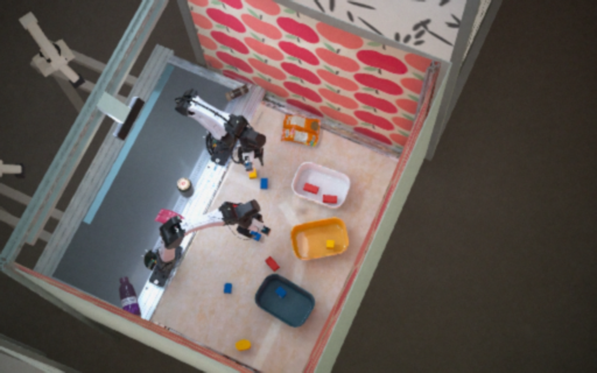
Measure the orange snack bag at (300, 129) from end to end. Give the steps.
Actual size ~ 16.8 cm
Endpoints: (283, 126), (319, 133)
Apparent size = sqrt((319 - 283)**2 + (133 - 126)**2) = 37 px
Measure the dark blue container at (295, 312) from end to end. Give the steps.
Actual size ~ 24.4 cm
Endpoints: (260, 285), (308, 314)
Apparent size = sqrt((308 - 260)**2 + (314 - 285)**2) = 56 px
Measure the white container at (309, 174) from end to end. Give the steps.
Actual size ~ 24.7 cm
Endpoints: (295, 175), (347, 194)
Apparent size = sqrt((347 - 295)**2 + (194 - 175)**2) = 55 px
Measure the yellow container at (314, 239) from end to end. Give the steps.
Actual size ~ 25.0 cm
Endpoints: (291, 244), (347, 233)
Apparent size = sqrt((347 - 291)**2 + (244 - 233)**2) = 57 px
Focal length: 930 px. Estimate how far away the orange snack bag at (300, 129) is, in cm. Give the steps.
Distance from the camera = focal length * actual size / apparent size = 930 * 16.8 / 37 = 422.3 cm
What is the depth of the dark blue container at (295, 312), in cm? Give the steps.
Distance from the camera = focal length * actual size / apparent size = 930 * 24.4 / 56 = 405.2 cm
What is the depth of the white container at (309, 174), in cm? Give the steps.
Distance from the camera = focal length * actual size / apparent size = 930 * 24.7 / 55 = 417.7 cm
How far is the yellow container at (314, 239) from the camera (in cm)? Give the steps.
Distance from the camera = focal length * actual size / apparent size = 930 * 25.0 / 57 = 407.9 cm
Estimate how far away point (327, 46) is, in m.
3.526
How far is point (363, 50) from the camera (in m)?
3.439
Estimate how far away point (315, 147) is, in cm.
421.2
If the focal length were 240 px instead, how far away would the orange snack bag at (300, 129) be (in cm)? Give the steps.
Distance from the camera = focal length * actual size / apparent size = 240 * 16.8 / 37 = 109.0 cm
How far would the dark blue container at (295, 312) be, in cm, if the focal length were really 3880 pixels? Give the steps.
Distance from the camera = focal length * actual size / apparent size = 3880 * 24.4 / 56 = 1690.6 cm
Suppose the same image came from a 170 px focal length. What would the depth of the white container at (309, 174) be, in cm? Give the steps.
Distance from the camera = focal length * actual size / apparent size = 170 * 24.7 / 55 = 76.3 cm
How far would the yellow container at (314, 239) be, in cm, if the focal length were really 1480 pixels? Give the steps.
Distance from the camera = focal length * actual size / apparent size = 1480 * 25.0 / 57 = 649.1 cm
